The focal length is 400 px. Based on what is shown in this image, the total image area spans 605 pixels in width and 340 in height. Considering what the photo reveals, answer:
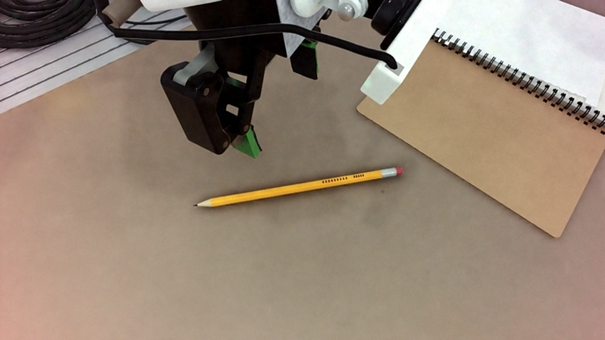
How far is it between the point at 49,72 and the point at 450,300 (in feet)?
1.989

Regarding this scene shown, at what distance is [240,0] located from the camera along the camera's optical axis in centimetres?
19.2

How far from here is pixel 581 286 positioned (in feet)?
1.033

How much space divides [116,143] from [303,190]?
0.179 metres

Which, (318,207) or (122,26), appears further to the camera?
(122,26)

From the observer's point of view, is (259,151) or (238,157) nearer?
(259,151)

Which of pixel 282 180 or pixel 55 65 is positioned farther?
pixel 55 65

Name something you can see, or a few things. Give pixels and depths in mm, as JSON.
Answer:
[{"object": "yellow pencil", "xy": [261, 193], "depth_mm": 338}]

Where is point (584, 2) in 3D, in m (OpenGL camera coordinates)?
(0.338, 0.201, -0.475)

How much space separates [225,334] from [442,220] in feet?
0.648

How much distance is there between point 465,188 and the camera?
353 millimetres

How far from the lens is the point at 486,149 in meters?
0.370

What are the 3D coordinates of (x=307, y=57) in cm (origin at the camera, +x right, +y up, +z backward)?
(0.4, 9.0, -31.9)

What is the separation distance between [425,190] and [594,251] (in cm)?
14.4

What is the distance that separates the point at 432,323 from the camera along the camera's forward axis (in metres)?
0.299

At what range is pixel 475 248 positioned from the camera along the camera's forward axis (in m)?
0.327

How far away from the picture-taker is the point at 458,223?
33.7 cm

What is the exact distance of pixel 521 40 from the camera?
43.0 cm
